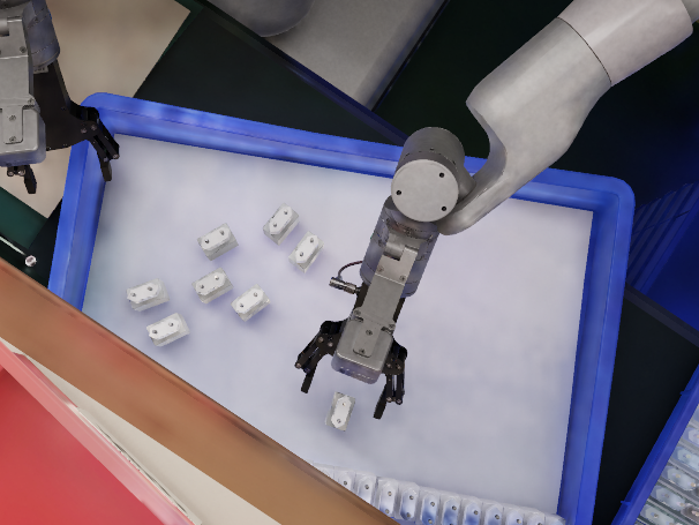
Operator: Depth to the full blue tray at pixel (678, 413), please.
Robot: about 1.23 metres
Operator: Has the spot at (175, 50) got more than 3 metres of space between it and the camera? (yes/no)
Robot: no
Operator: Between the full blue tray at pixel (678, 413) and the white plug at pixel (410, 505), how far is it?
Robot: about 0.32 metres
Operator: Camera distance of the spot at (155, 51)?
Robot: about 1.27 metres
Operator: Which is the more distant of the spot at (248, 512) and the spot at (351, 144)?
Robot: the spot at (351, 144)
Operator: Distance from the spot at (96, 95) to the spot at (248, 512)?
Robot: about 0.56 metres
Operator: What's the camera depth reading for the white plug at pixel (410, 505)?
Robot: about 1.17 metres
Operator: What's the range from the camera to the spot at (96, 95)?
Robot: about 1.17 metres
